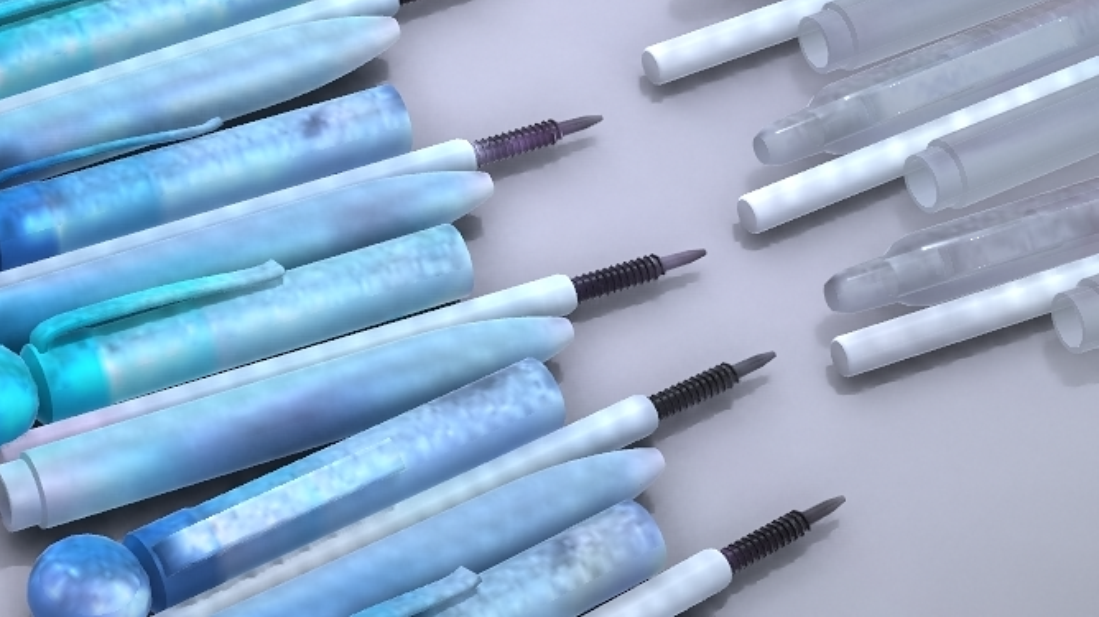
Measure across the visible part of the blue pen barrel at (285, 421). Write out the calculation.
Real span: about 1.1 cm
Edges: (272, 376), (294, 452)
Apparent span = sqrt((294 - 272)^2 + (452 - 376)^2) = 79 px
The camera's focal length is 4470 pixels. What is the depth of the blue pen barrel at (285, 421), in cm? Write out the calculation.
Distance from the camera = focal length * real span / apparent span = 4470 * 1.1 / 79 = 62.2 cm
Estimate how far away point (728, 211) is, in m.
0.663
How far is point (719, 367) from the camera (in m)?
0.634
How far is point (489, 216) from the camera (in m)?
0.659
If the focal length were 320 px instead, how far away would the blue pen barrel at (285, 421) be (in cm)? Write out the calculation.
Distance from the camera = focal length * real span / apparent span = 320 * 1.1 / 79 = 4.5 cm
